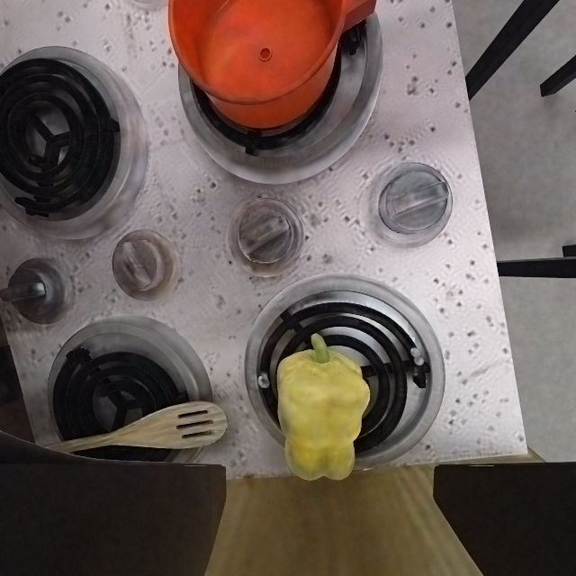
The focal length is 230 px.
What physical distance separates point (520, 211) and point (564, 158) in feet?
0.582

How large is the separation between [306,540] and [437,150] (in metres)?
0.246

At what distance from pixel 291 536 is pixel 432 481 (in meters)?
0.094

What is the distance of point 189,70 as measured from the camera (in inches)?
4.50

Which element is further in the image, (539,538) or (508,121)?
(508,121)

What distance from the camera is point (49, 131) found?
16.8 centimetres

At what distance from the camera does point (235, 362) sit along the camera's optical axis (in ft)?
0.565

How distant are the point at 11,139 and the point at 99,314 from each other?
13.5 cm

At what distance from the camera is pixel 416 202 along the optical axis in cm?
12.9

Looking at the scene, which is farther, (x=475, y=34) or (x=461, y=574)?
(x=475, y=34)

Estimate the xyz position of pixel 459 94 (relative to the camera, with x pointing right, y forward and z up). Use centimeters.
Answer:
(10.6, 14.1, 12.0)

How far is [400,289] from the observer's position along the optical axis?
0.154m

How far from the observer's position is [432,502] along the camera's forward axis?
0.442 feet

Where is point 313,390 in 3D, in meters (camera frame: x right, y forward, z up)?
(0.011, 0.099, -0.044)

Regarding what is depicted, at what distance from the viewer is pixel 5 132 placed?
0.164 m

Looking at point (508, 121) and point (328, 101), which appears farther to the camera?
point (508, 121)

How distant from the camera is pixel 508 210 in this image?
676 mm
